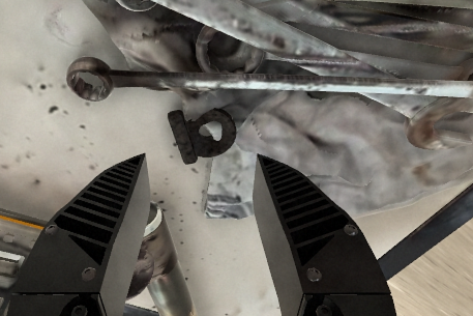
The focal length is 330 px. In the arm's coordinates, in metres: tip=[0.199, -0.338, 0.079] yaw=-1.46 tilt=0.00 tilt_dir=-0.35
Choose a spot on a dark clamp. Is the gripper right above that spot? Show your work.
Dark clamp: at (191, 147)
Where the gripper would land: (201, 125)
Offset right in the image ≈ -0.005 m
Offset up in the image ≈ -0.011 m
Image right, in the arm's axes = (cos(yaw), sin(yaw)) = (cos(-1.46), sin(-1.46)) = (0.111, -0.994)
Image up, in the arm's axes = (-sin(yaw), cos(yaw)) = (0.994, 0.111)
Move = offset right · image right + offset up · image up = -0.005 · (0.111, -0.994) + (-0.011) · (0.994, 0.111) = (-0.011, 0.004) m
New position = tip + move = (0.199, -0.338) + (-0.011, 0.004) = (0.188, -0.334) m
Distance to move = √((-0.011)² + 0.004²) = 0.012 m
Lined up (within 0.02 m)? 0.012 < 0.02, so yes
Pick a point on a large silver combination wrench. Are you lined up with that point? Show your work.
Large silver combination wrench: at (270, 37)
Where the gripper would land: (201, 125)
Offset right in the image ≈ 0.030 m
Offset up in the image ≈ 0.050 m
Image right, in the arm's axes = (cos(yaw), sin(yaw)) = (cos(-1.46), sin(-1.46)) = (0.111, -0.994)
Image up, in the arm's axes = (-sin(yaw), cos(yaw)) = (0.994, 0.111)
Move = offset right · image right + offset up · image up = 0.030 · (0.111, -0.994) + 0.050 · (0.994, 0.111) = (0.053, -0.024) m
New position = tip + move = (0.199, -0.338) + (0.053, -0.024) = (0.252, -0.362) m
Distance to move = √(0.053² + (-0.024)²) = 0.058 m
Lined up (within 0.02 m)? 0.058 ≥ 0.02, so no
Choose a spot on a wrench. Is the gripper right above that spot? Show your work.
Wrench: at (440, 35)
Where the gripper would land: (201, 125)
Offset right in the image ≈ 0.108 m
Offset up in the image ≈ 0.048 m
Image right, in the arm's axes = (cos(yaw), sin(yaw)) = (cos(-1.46), sin(-1.46)) = (0.111, -0.994)
Image up, in the arm's axes = (-sin(yaw), cos(yaw)) = (0.994, 0.111)
Move = offset right · image right + offset up · image up = 0.108 · (0.111, -0.994) + 0.048 · (0.994, 0.111) = (0.060, -0.102) m
New position = tip + move = (0.199, -0.338) + (0.060, -0.102) = (0.259, -0.440) m
Distance to move = √(0.060² + (-0.102)²) = 0.118 m
Lined up (within 0.02 m)? 0.118 ≥ 0.02, so no
